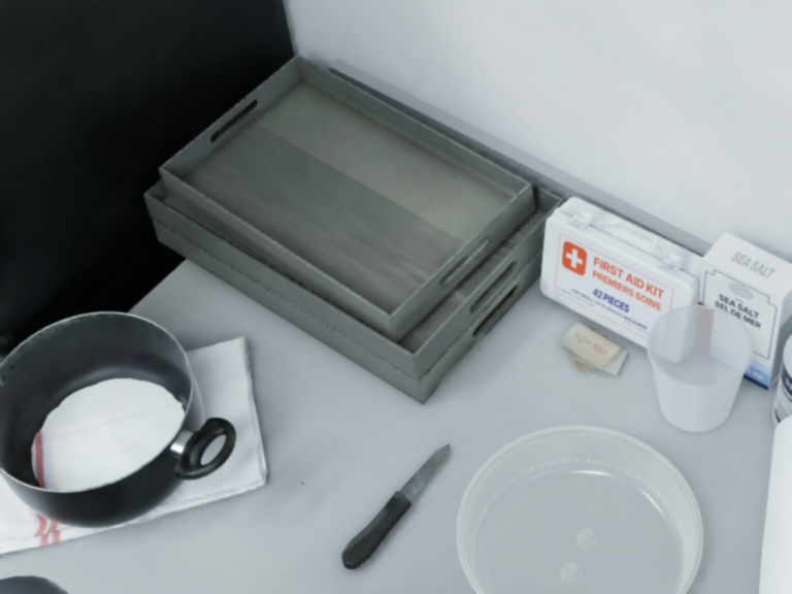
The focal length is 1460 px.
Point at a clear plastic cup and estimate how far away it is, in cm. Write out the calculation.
Pixel: (692, 386)
Endpoints: (668, 421), (716, 307)
Size in pixels = √((716 - 668)² + (421 - 307)²) = 124 px
True size ≈ 14.1 cm
Depth = focal length · true size / size in pixels = 1460 · 14.1 / 124 = 166.0 cm
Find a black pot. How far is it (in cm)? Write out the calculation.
Pixel: (39, 366)
Endpoints: (118, 312), (118, 524)
Size in pixels = 524 - 312 = 212 px
True size ≈ 25.5 cm
Depth = focal length · true size / size in pixels = 1460 · 25.5 / 212 = 175.6 cm
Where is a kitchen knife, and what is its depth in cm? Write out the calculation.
Pixel: (398, 504)
Endpoints: (344, 566), (446, 455)
Size in pixels = √((446 - 344)² + (566 - 455)²) = 151 px
True size ≈ 17.7 cm
Depth = focal length · true size / size in pixels = 1460 · 17.7 / 151 = 171.1 cm
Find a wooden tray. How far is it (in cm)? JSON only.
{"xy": [334, 171], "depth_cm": 186.6}
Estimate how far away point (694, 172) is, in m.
1.629
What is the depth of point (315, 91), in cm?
196.3
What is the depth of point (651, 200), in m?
1.716
